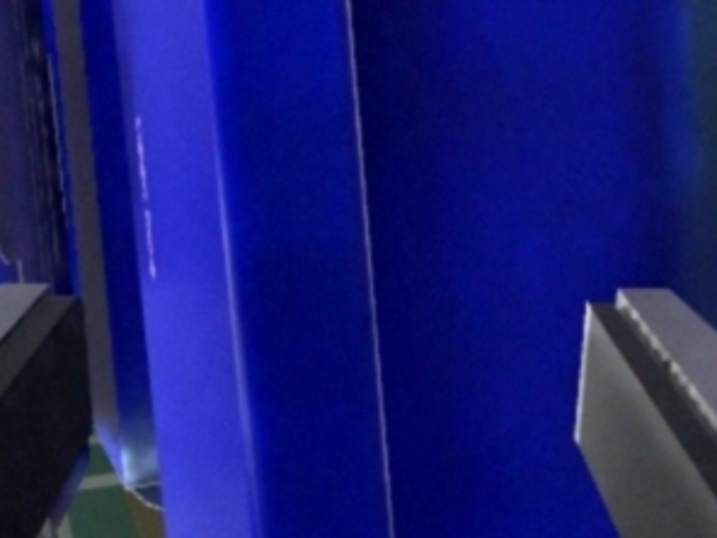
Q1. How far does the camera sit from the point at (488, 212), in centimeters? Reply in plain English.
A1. In camera coordinates, the point at (488, 212) has a depth of 13 centimeters.

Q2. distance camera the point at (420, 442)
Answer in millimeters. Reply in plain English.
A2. The estimated depth of the point at (420, 442) from the camera is 123 millimeters.

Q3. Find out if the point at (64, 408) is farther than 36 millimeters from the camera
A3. Yes

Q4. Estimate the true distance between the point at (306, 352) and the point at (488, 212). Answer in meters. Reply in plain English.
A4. In the real scene, the point at (306, 352) and the point at (488, 212) are separated by 0.04 meters, point to point.

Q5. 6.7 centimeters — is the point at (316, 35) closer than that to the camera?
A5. No

